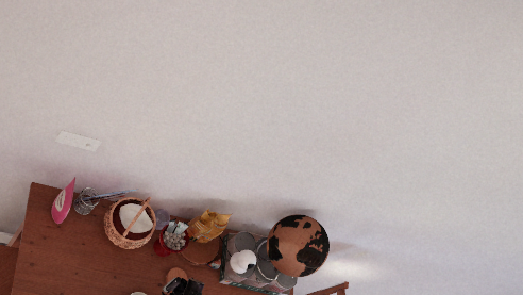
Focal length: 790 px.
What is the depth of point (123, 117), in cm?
256.3
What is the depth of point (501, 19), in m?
1.98
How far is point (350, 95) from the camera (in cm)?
235.0
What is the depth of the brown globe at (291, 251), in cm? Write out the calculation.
Actual size ≈ 23.9 cm
Edges: (287, 216), (295, 276)
Size in the image = √((295 − 287)² + (276 − 216)²) = 61 px
Distance = focal length × actual size ÷ size in the image = 790 × 23.9 ÷ 61 = 309.5 cm
